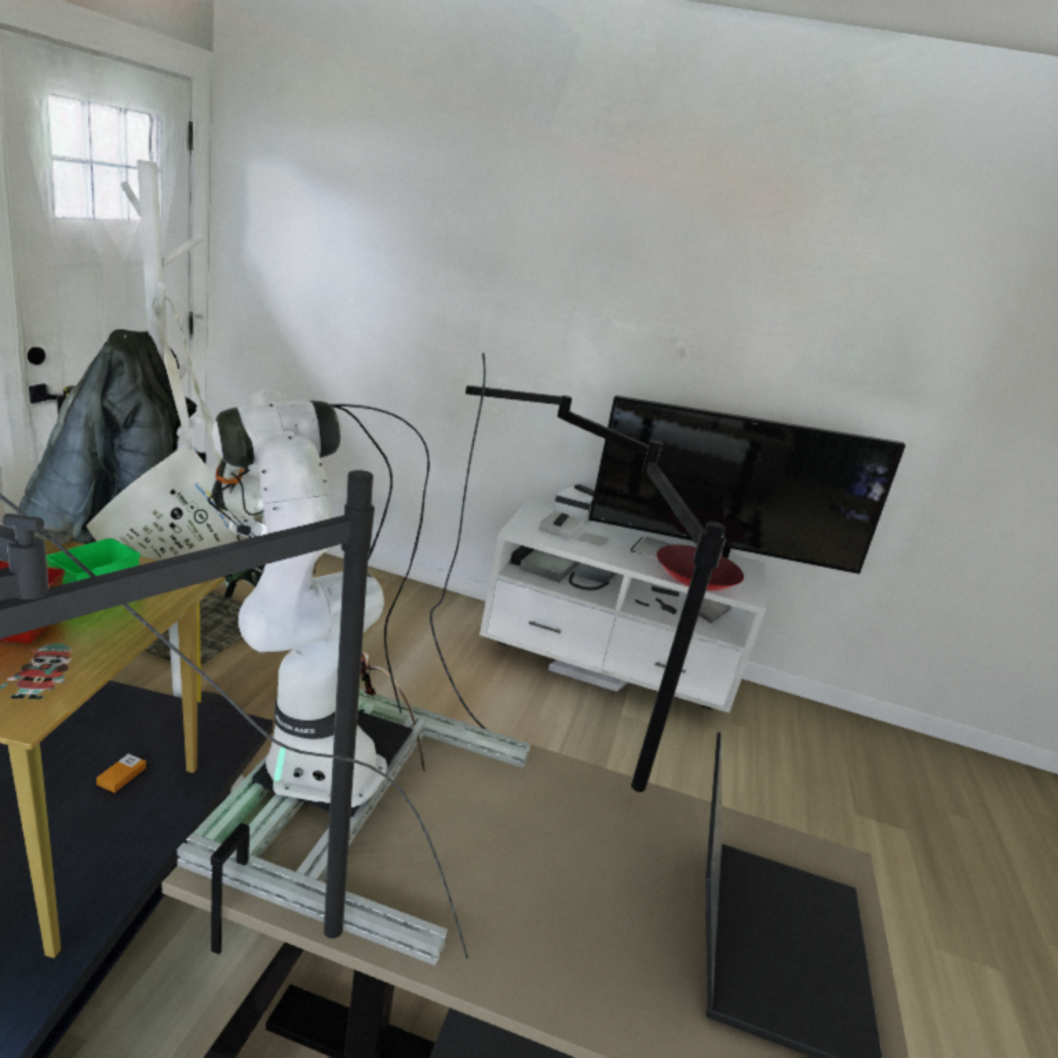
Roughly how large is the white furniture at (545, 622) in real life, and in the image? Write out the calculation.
Physical span ~ 50.2 cm
Opposite edges: (491, 606), (608, 641)
Apparent span = sqrt((608 - 491)**2 + (641 - 606)**2) = 122 px
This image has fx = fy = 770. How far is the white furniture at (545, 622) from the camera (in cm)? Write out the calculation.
Distance from the camera = focal length * physical span / apparent span = 770 * 50.2 / 122 = 316.8 cm
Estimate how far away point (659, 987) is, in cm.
120.5
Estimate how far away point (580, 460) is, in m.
3.395
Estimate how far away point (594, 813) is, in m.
1.528
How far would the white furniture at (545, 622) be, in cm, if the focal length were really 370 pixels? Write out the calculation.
Distance from the camera = focal length * physical span / apparent span = 370 * 50.2 / 122 = 152.2 cm
